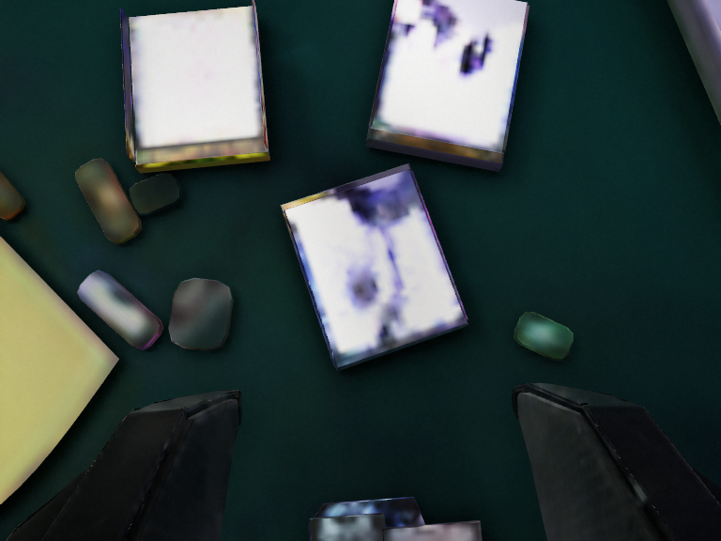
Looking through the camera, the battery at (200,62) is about 0.141 m away.
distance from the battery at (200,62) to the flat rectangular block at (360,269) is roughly 0.053 m
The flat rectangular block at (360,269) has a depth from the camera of 0.133 m.
